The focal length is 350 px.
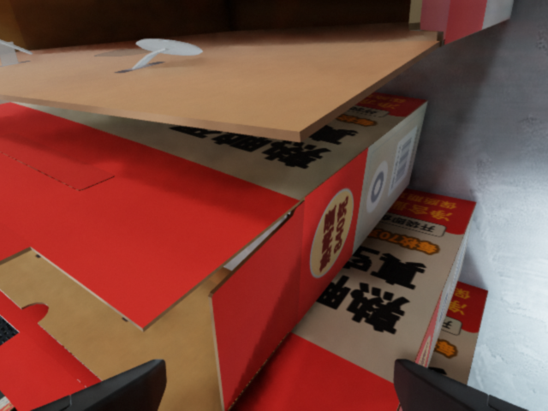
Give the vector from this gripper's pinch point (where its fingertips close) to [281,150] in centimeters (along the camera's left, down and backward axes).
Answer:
(-0.2, -9.0, -8.4)

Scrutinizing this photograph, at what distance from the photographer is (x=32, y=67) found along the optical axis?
6.13 inches

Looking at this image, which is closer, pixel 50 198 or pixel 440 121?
pixel 50 198

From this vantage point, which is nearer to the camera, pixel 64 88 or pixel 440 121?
pixel 64 88

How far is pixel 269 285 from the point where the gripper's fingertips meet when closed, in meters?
0.04

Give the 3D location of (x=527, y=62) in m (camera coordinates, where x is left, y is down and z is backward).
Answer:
(-0.193, -0.109, -0.266)

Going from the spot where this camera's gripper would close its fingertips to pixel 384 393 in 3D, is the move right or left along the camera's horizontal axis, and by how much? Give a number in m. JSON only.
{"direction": "right", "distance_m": 0.051}

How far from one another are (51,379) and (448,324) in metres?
0.31

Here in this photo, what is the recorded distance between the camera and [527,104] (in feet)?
0.91

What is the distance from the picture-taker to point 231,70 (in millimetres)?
97

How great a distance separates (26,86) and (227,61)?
0.202ft

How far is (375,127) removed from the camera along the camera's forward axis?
0.25 meters

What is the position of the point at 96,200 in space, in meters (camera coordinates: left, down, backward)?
(0.078, -0.002, -0.157)

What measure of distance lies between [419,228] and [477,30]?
177 mm

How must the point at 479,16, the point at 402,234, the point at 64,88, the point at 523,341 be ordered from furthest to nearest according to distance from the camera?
1. the point at 523,341
2. the point at 402,234
3. the point at 479,16
4. the point at 64,88

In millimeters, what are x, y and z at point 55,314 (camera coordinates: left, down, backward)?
(132, 66, -217)

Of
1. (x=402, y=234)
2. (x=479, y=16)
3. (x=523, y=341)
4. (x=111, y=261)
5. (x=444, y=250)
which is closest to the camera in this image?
(x=111, y=261)

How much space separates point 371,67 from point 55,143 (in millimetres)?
201

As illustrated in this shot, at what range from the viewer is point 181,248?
12.9 cm

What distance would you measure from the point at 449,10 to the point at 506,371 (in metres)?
0.43

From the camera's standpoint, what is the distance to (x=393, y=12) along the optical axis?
302mm

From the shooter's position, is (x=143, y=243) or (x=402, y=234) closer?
(x=143, y=243)

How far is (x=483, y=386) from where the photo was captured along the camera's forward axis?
16.25 inches

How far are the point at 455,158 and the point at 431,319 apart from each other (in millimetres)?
177

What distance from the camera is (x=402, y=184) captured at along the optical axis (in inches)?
13.23

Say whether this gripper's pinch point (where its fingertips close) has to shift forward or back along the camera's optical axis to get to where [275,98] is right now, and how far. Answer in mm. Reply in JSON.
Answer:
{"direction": "back", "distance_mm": 58}

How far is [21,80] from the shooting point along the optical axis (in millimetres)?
124
